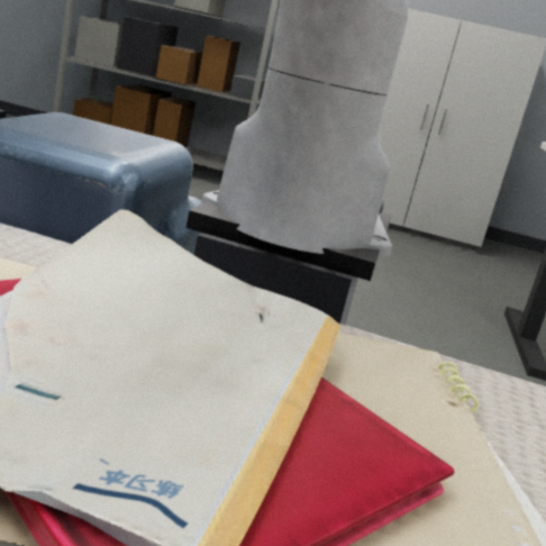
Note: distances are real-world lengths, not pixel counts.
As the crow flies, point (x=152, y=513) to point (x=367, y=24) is 430 mm.
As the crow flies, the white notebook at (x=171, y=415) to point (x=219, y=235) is 345 mm.
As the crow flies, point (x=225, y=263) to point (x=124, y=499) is 385 mm.
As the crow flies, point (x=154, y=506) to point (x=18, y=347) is 98 mm.
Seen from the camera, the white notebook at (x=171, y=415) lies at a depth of 250 mm.
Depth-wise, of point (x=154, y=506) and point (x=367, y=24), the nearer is point (x=154, y=506).
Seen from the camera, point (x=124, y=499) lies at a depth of 203 mm.
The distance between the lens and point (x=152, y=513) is 199 mm.
